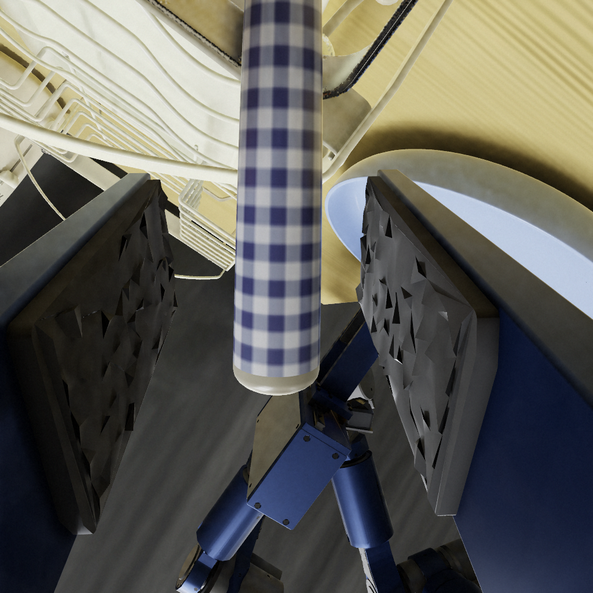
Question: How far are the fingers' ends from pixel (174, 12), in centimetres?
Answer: Roughly 4.3 cm.

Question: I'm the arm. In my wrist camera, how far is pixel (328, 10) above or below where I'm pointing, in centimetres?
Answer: 4.9 cm up.

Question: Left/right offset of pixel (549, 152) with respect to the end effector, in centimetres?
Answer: 12.5 cm to the right.

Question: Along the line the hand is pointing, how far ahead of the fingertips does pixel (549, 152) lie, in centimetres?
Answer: Roughly 12.8 cm.

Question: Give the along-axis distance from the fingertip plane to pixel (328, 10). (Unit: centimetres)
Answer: Roughly 16.0 cm.

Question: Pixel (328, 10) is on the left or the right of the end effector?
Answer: Right.

